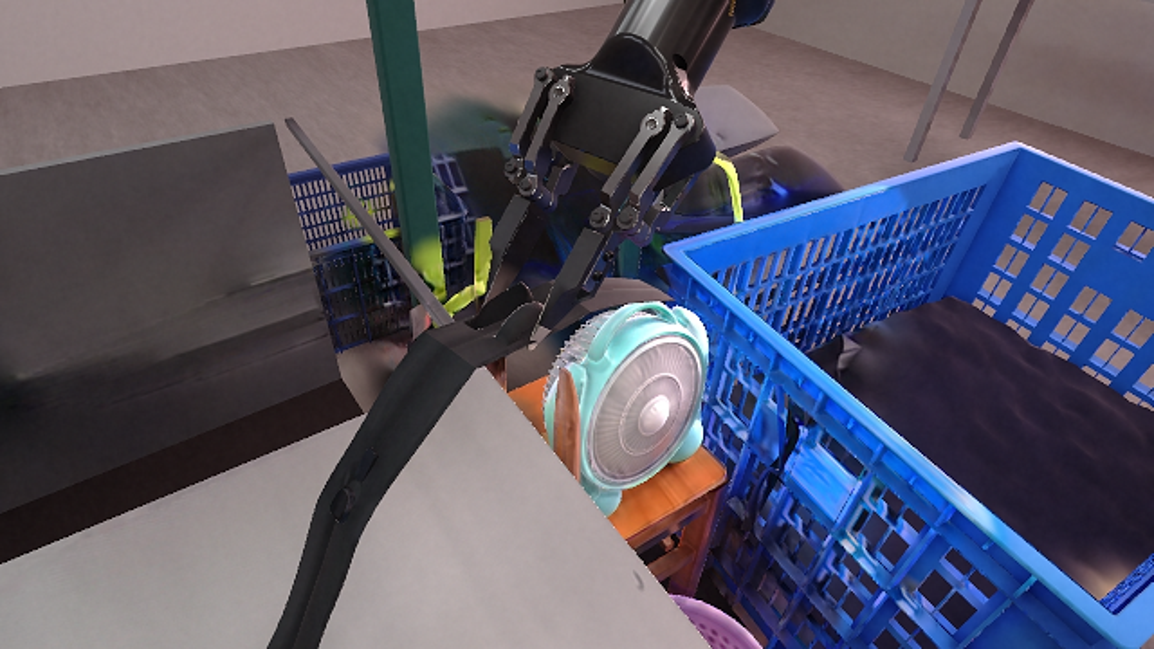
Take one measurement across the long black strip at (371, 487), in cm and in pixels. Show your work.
Real span ≈ 18.4 cm
Endpoints: (283, 612), (516, 284)
Apparent span = √((516 - 283)² + (612 - 284)²) = 402 px
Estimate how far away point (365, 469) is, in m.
0.262
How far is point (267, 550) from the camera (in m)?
0.377
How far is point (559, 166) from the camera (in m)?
0.314
